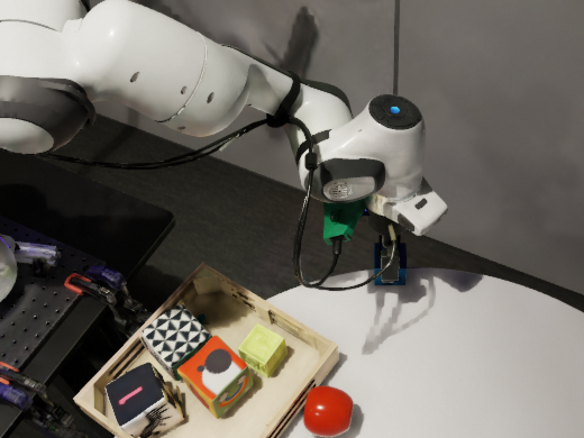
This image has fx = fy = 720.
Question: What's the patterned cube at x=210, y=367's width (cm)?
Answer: approximately 9.9 cm

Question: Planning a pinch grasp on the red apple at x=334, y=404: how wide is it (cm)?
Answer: approximately 7.2 cm

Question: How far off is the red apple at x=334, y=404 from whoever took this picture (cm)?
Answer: approximately 106.4 cm

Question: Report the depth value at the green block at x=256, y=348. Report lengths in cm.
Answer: approximately 113.4 cm

